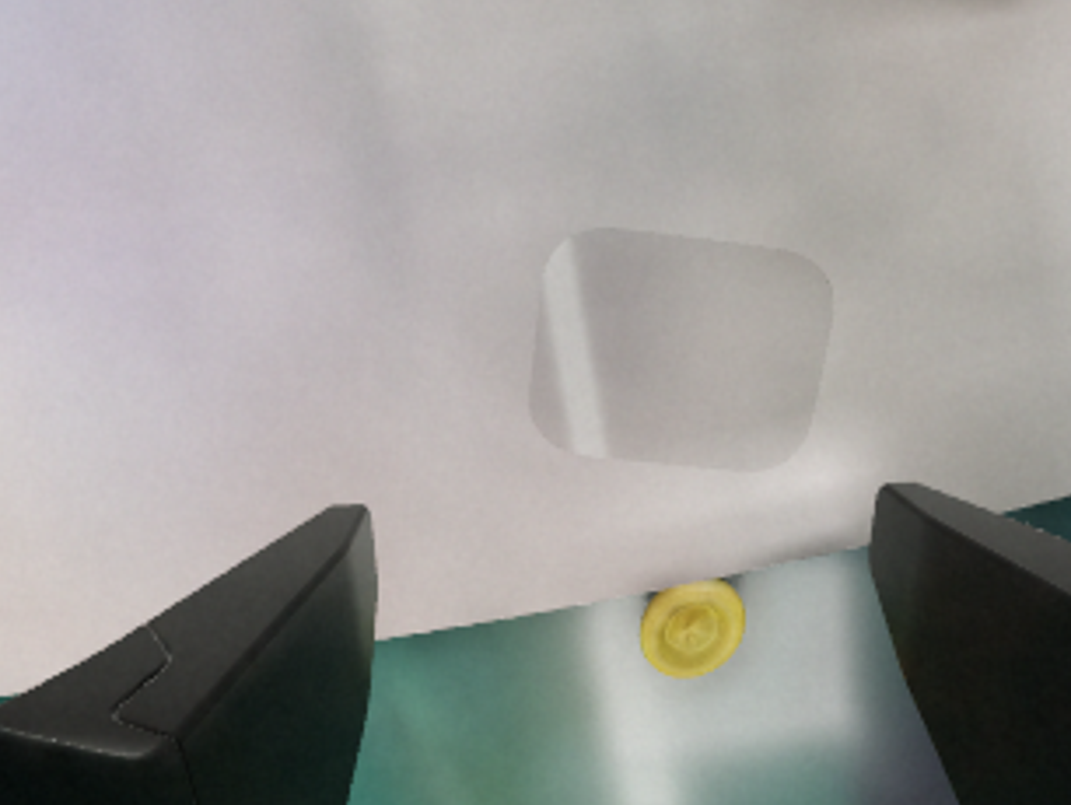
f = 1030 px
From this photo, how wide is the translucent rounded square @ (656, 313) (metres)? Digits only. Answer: 0.044
